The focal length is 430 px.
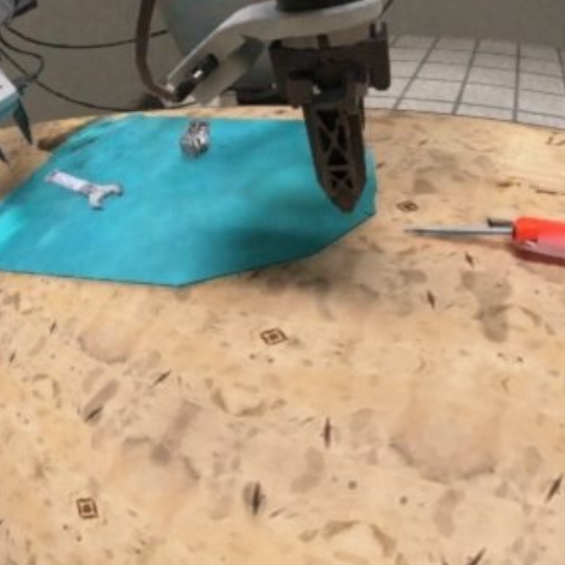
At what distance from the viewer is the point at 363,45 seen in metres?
0.184

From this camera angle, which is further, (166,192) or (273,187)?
(166,192)

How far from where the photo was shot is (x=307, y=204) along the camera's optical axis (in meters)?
0.341

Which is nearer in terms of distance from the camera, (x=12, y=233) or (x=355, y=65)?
(x=355, y=65)

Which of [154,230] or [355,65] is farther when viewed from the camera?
[154,230]

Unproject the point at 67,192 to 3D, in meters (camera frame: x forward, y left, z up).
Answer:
(0.454, 0.251, 0.104)

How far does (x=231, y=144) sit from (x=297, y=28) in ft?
0.884

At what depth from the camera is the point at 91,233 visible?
14.98 inches

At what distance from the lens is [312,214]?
1.085ft

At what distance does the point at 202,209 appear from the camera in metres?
0.366

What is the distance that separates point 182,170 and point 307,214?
16.4 centimetres

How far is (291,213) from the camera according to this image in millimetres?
337

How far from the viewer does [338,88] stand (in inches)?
7.81

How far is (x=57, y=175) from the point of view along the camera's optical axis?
0.487 meters

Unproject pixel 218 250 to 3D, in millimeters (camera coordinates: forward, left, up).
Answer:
(324, 49, 24)

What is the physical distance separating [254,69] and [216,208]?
301mm

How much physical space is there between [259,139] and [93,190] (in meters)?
0.188
